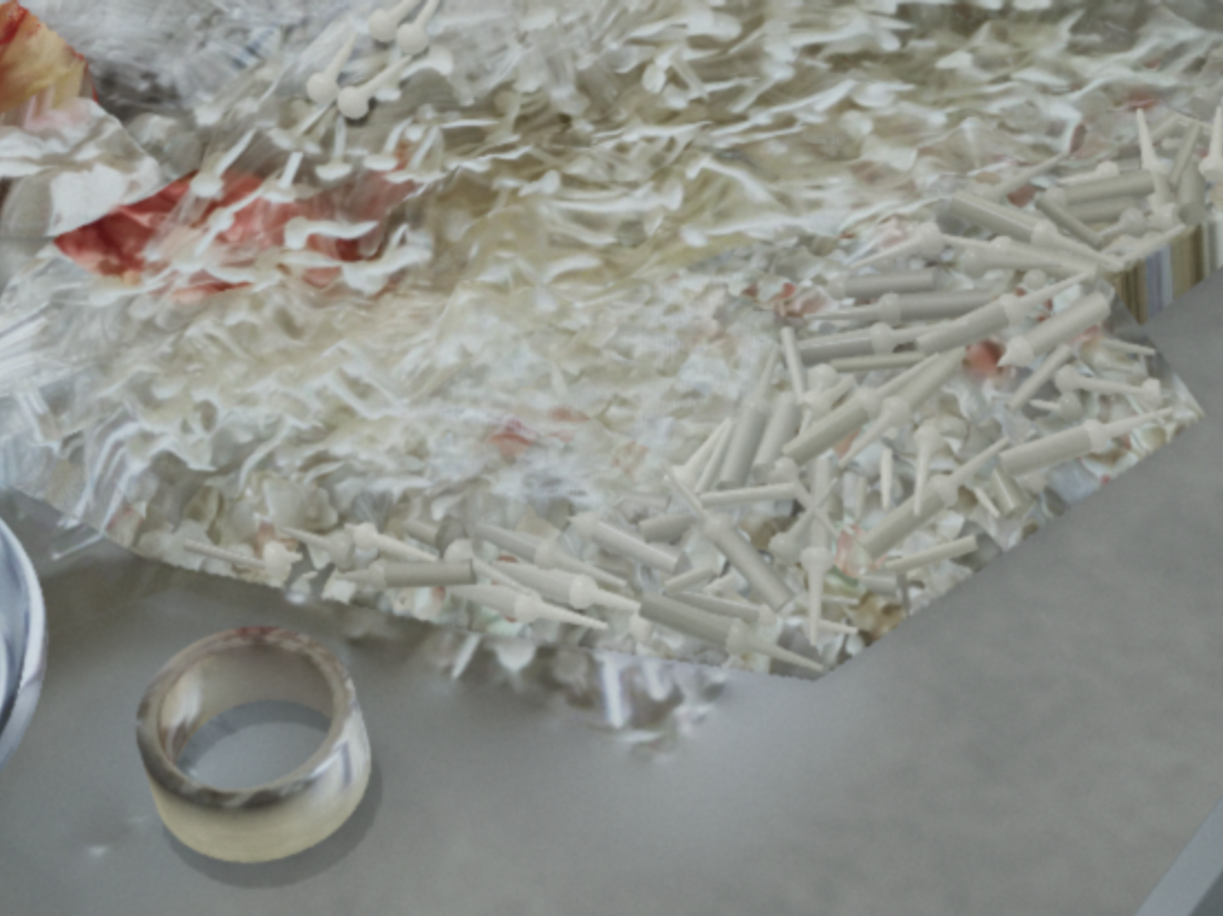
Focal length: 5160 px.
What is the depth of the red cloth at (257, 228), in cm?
244.9
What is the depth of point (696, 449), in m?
2.277
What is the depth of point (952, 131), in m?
2.389
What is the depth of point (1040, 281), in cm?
230.4
